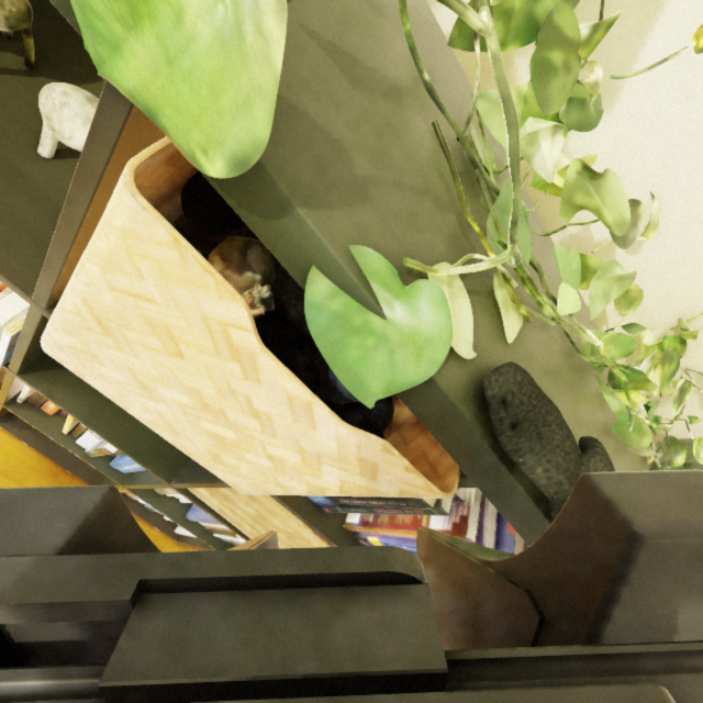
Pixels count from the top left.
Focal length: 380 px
1. Pixel (643, 35) is how far from the camera? Answer in a sentence.
I'd estimate 38.5 cm.
2. Compute the depth of the potted trailing plant @ (519, 111) in camera coordinates. Tell me briefly.
Close to 33.8 cm.
3. How far is it from the potted trailing plant @ (519, 111) over to the light tan container @ (214, 374)? Answer in a sentence.
The distance is about 34.5 cm.
4. Guess how far the light tan container @ (214, 374) is from the lens. Answer in a sentence.
That's 29.3 cm.
5. Please report the distance between the lens and pixel (487, 486). Answer in a sentence.
Pixel (487, 486) sits about 31.0 cm away.
6. From the camera's point of view, is pixel (174, 152) or pixel (76, 77) farther away? Answer in a sentence.
Pixel (76, 77) is further away.
